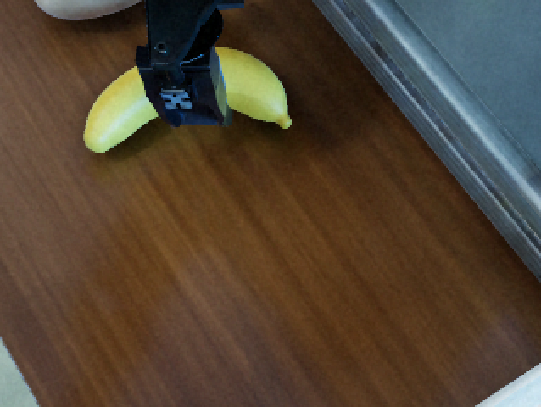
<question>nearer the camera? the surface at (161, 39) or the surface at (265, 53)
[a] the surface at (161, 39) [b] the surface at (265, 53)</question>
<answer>[a]</answer>
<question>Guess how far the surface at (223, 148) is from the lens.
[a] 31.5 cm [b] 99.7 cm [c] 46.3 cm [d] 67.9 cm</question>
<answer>[c]</answer>
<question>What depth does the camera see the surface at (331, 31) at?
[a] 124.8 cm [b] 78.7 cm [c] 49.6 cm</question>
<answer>[c]</answer>
